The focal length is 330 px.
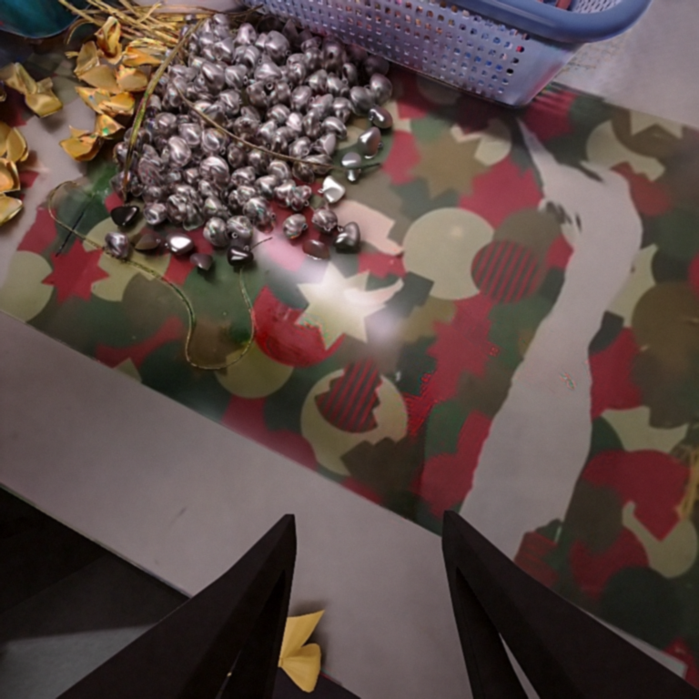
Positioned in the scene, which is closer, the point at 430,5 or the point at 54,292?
the point at 430,5

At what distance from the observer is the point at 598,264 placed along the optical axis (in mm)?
191

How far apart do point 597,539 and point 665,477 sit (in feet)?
0.159

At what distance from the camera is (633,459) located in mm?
172

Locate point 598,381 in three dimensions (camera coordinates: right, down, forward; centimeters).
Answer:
(13.6, 1.8, 17.9)

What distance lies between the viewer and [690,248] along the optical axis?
0.626ft

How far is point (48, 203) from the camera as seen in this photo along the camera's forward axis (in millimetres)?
211

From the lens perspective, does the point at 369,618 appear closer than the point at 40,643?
Yes

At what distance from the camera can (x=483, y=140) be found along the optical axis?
0.208 meters

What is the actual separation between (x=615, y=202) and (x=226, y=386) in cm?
25.5

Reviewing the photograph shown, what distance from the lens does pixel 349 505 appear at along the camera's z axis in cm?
17.2

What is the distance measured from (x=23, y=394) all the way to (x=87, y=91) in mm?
190

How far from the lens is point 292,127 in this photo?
206 millimetres

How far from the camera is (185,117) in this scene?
8.19 inches

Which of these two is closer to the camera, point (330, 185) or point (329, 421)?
point (329, 421)

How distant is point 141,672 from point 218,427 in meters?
0.142

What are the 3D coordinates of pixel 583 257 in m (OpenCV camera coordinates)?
(0.137, -0.054, 0.192)
